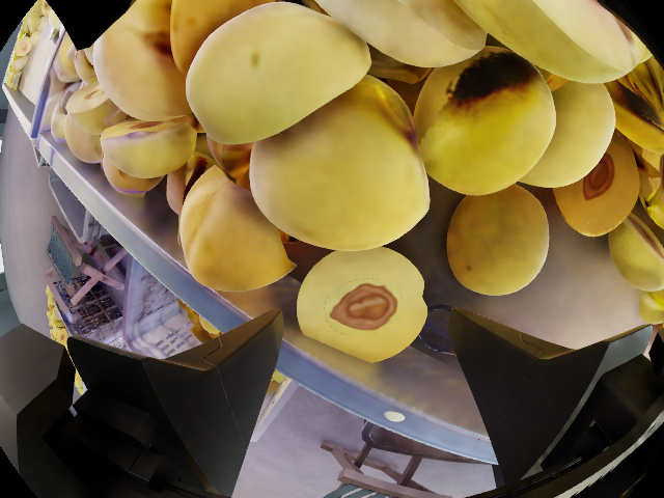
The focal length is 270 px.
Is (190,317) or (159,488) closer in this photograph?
(159,488)

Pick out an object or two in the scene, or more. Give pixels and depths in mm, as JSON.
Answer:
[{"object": "slatted seat", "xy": [356, 480], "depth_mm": 380}]

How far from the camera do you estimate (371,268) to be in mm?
126

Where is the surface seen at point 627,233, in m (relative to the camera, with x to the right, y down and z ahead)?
(0.157, -0.008, 0.078)

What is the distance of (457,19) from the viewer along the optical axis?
48mm

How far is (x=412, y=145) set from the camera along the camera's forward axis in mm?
76

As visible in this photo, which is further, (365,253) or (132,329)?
(132,329)

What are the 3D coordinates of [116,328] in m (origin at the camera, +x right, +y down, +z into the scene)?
(-0.823, 0.303, 0.751)

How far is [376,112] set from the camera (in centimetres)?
6.7

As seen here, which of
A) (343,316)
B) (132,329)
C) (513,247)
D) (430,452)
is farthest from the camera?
(132,329)

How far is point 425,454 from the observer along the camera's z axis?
12.15 inches

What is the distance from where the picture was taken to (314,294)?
0.415ft

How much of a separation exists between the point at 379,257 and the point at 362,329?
36 millimetres

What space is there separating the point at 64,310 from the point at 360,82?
0.97 metres

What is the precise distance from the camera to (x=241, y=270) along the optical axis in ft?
0.34

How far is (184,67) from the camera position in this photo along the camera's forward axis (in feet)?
0.23

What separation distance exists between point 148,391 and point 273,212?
0.215 feet

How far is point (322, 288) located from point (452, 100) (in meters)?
0.10
